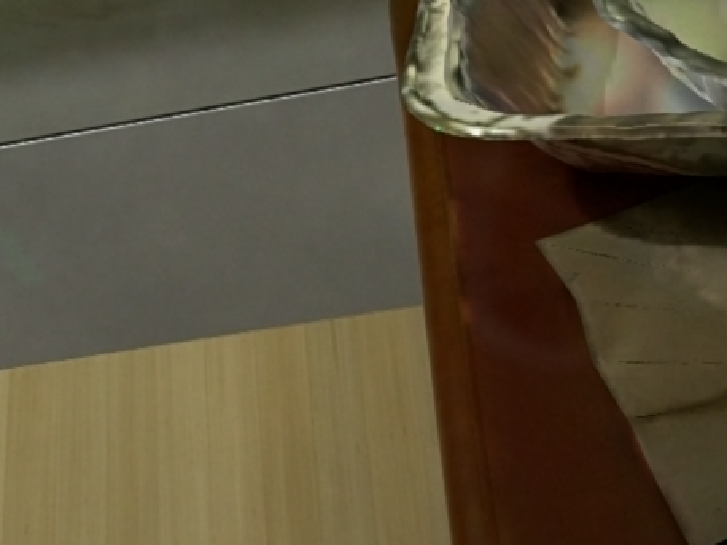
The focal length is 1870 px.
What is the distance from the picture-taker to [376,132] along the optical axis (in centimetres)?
129.3

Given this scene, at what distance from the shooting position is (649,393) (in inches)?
21.50

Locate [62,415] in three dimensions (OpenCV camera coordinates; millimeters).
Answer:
(-126, 60, 777)

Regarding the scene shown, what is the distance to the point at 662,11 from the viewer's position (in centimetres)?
64.0

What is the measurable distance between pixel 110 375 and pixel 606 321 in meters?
0.287

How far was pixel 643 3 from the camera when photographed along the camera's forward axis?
2.112ft

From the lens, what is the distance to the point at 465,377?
56.5cm

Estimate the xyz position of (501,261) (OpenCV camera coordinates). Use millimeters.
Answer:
(43, -3, 589)

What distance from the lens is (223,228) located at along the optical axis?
135.5cm

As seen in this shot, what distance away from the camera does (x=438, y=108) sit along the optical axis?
0.556 m

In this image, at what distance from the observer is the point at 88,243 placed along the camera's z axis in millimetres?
1355

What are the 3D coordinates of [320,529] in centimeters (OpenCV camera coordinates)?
(-1.7, 10.0, 72.3)

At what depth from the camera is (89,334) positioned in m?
1.437
